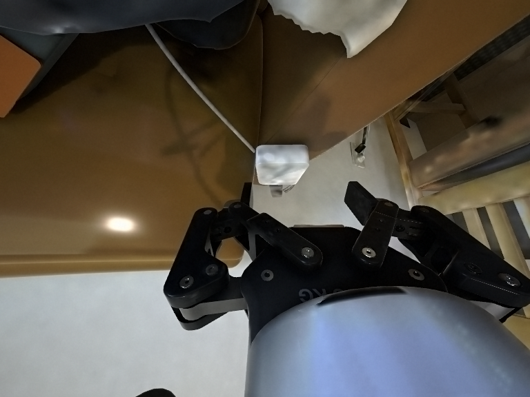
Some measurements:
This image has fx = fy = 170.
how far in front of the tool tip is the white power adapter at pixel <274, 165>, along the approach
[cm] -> 6.4 centimeters
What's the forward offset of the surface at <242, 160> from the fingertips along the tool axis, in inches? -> 3.2 inches
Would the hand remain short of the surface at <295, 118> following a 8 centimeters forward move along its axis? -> no
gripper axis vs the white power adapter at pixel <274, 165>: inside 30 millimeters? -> yes
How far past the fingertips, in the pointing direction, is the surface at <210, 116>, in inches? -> 3.2 inches
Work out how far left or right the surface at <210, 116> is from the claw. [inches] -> 3.9 inches left
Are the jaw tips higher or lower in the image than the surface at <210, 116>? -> lower
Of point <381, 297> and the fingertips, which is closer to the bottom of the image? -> point <381, 297>
